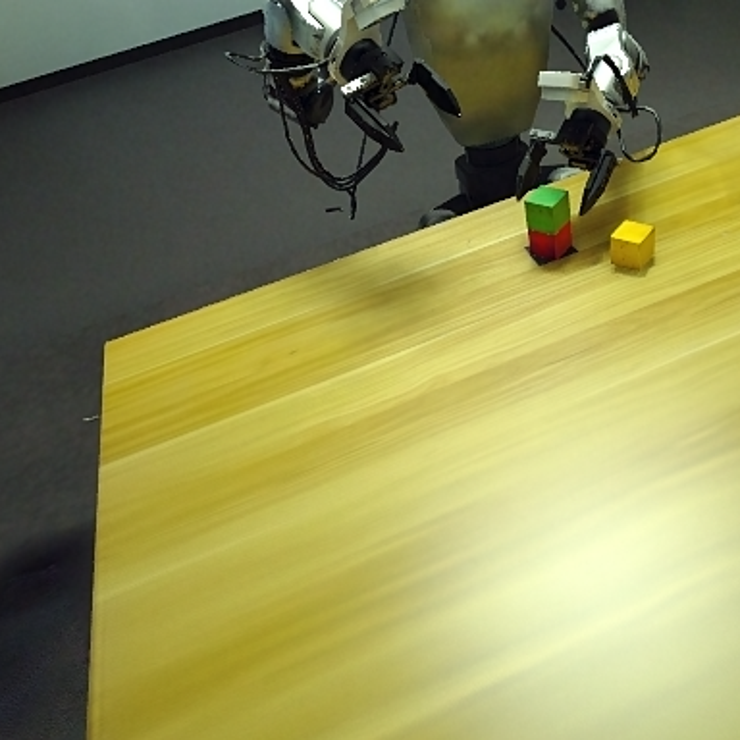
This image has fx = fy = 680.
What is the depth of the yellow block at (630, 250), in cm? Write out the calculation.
Physical size ≈ 5.3 cm
Edge pixels: (627, 267), (637, 223)
Apparent size = √((637 - 627)² + (267 - 223)²) = 45 px
Distance from the camera = focal length · physical size / apparent size = 680 · 5.3 / 45 = 80.1 cm
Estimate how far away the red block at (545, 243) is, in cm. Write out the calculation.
Physical size ≈ 5.4 cm
Edge pixels: (530, 247), (572, 237)
Apparent size = √((572 - 530)² + (247 - 237)²) = 43 px
Distance from the camera = focal length · physical size / apparent size = 680 · 5.4 / 43 = 85.4 cm
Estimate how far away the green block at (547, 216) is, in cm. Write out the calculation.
Physical size ≈ 5.5 cm
Edge pixels: (547, 187), (547, 233)
Apparent size = 233 - 187 = 46 px
Distance from the camera = focal length · physical size / apparent size = 680 · 5.5 / 46 = 81.3 cm
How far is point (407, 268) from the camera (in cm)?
89.7
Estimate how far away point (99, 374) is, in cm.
215.1
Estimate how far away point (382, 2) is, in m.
0.670
